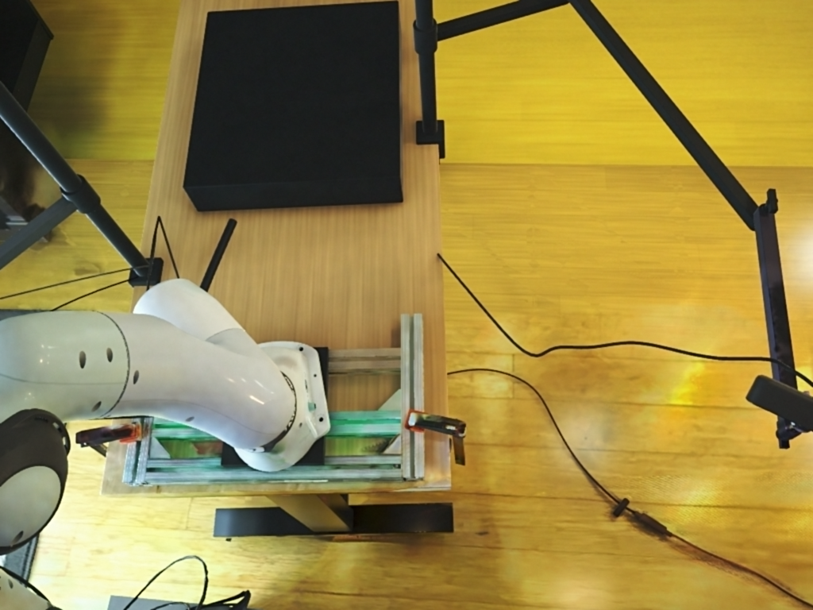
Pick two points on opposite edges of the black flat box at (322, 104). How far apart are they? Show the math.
True span ~ 42.3 cm
Opposite edges: (193, 110), (402, 101)
Span in pixels = sqrt((402 - 193)**2 + (110 - 101)**2) = 209 px
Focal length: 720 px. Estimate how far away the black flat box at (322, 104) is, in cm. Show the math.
Distance = focal length * true span / span in pixels = 720 * 42.3 / 209 = 145.7 cm
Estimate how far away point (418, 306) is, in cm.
133.9
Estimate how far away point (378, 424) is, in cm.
121.1
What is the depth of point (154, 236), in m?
1.287
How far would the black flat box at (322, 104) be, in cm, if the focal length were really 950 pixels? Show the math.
Distance = focal length * true span / span in pixels = 950 * 42.3 / 209 = 192.3 cm
